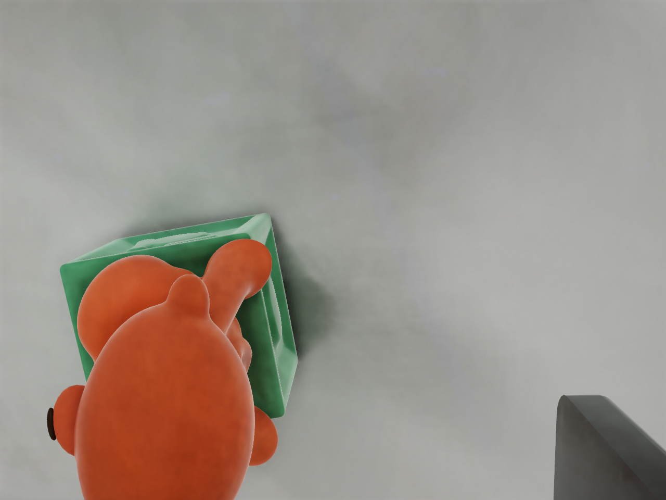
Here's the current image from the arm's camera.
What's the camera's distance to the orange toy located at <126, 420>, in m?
The camera is 0.147 metres from the orange toy located at <126, 420>.
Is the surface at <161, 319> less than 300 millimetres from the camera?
Yes.
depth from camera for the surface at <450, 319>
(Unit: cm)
Depth: 27.6 centimetres.
